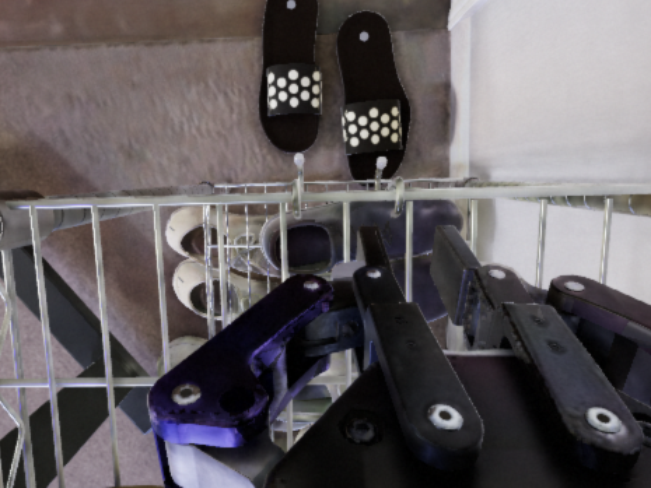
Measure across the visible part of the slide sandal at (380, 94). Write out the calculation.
True size ≈ 10.5 cm
Edges: (344, 98), (405, 92)
Size in pixels = sqrt((405 - 344)^2 + (98 - 92)^2) = 61 px
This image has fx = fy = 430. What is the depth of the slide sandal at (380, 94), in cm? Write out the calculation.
Distance = focal length * true size / size in pixels = 430 * 10.5 / 61 = 74.0 cm
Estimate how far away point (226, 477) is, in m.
0.076
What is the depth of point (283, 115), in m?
0.743
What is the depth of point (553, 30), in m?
0.449
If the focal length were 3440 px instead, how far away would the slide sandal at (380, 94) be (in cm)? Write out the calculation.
Distance = focal length * true size / size in pixels = 3440 * 10.5 / 61 = 592.1 cm
